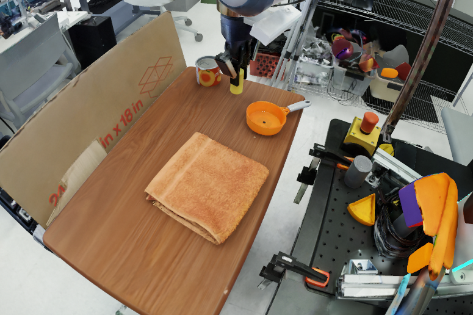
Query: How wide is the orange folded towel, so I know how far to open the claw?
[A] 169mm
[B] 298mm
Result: [A] 169mm
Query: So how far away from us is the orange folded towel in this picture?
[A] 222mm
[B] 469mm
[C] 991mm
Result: [B] 469mm
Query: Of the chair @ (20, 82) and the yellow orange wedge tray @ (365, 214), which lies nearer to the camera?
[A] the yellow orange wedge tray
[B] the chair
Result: [A] the yellow orange wedge tray
